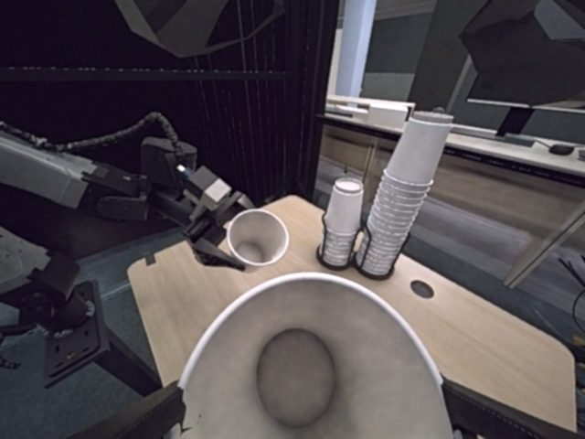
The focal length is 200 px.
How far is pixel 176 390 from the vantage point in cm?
6.1

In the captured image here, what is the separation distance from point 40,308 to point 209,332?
46.9 cm

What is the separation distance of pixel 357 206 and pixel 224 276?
0.366m

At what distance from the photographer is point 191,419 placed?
67 millimetres

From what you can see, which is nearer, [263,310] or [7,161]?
[263,310]

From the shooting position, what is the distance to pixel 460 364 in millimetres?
365

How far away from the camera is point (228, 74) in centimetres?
114.4

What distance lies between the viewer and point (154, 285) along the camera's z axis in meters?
0.487

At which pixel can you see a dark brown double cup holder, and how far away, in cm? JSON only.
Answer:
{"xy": [327, 265], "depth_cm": 53.0}

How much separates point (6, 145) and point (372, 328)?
411 millimetres

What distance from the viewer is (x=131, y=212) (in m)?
0.306

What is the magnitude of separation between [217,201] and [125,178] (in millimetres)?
189

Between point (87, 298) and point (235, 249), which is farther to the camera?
point (87, 298)

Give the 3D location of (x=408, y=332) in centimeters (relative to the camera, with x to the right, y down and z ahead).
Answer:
(4.2, 4.1, 7.4)

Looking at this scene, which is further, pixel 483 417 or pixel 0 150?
pixel 0 150

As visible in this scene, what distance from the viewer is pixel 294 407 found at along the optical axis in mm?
139

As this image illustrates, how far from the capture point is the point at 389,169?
0.389 meters

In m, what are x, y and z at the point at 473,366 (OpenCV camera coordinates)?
(0.325, 0.263, 0.363)
